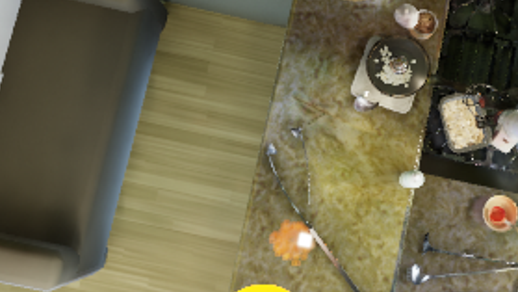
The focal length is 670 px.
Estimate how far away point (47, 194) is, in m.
2.620
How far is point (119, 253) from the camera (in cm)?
304.0
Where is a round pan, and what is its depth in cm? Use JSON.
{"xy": [407, 64], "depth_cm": 205.6}
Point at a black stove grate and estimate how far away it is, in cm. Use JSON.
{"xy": [450, 21], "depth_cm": 229.6}
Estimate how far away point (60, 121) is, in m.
2.657
